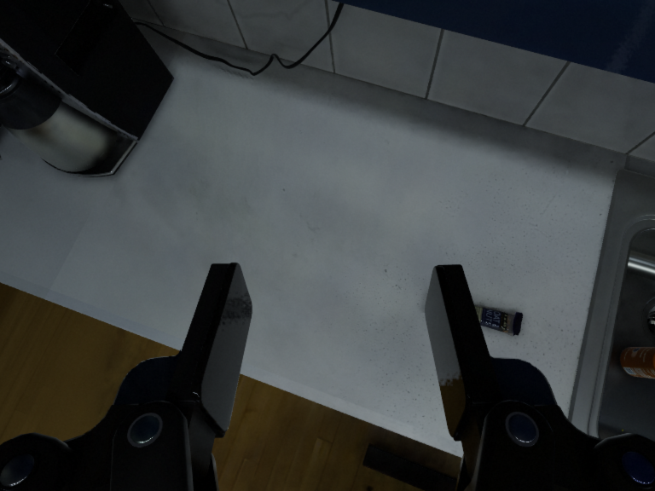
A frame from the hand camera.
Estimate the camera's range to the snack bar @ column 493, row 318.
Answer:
65.9 cm
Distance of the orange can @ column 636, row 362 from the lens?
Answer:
70.2 cm
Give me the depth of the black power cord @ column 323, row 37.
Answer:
63.3 cm
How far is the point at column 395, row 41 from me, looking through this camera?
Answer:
68.1 cm
